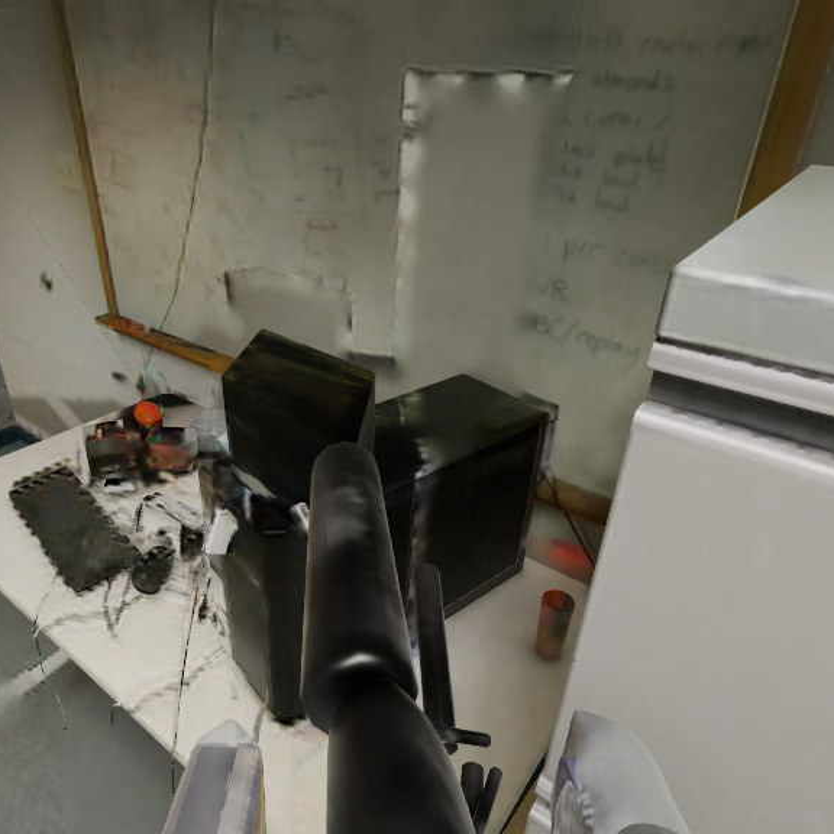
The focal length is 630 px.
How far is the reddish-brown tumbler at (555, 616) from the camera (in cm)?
115.0
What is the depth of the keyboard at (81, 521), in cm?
140.4
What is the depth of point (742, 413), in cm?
26.9
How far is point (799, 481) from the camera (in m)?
0.250
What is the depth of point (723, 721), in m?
0.311
